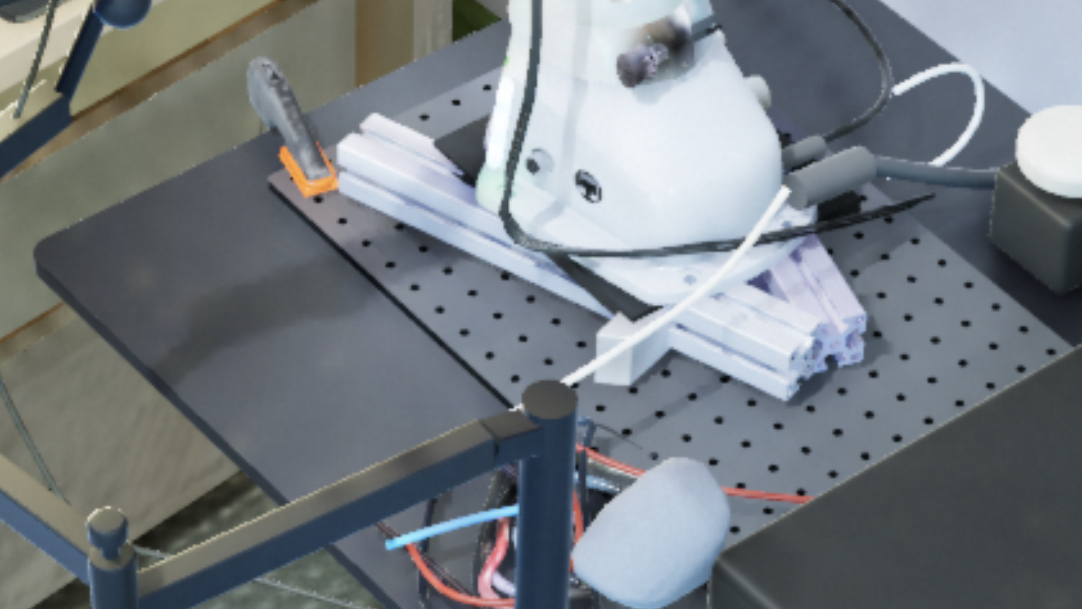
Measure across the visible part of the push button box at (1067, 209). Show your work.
Physical size ≈ 11.8 cm
Endpoints: (1058, 292), (1079, 105)
Apparent size = √((1079 - 1058)² + (292 - 105)²) = 188 px
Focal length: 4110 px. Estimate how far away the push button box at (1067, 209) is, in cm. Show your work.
Distance from the camera = focal length · physical size / apparent size = 4110 · 11.8 / 188 = 258.0 cm
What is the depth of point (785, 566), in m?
2.21
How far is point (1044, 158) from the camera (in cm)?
253.9
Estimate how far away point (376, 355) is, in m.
2.50
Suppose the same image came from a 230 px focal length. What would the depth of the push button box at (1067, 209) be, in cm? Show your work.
Distance from the camera = focal length · physical size / apparent size = 230 · 11.8 / 188 = 14.4 cm
